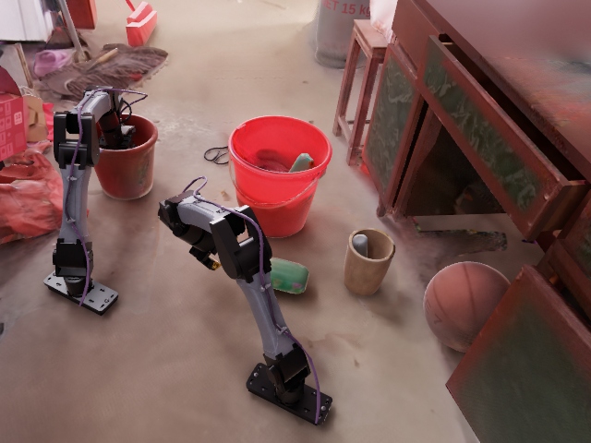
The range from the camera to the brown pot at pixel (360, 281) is 4.3 ft.
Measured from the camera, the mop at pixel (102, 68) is 6.8 ft away.
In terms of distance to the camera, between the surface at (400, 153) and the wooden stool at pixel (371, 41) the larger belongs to the wooden stool at pixel (371, 41).
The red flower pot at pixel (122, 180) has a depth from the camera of 4.9 ft.
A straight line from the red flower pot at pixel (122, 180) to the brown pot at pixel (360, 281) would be 2.6 ft long.
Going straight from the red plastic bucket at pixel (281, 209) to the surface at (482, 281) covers 1.9 ft.
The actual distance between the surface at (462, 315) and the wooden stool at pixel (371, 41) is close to 2.9 ft.
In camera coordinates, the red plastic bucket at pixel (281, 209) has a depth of 4.5 ft.
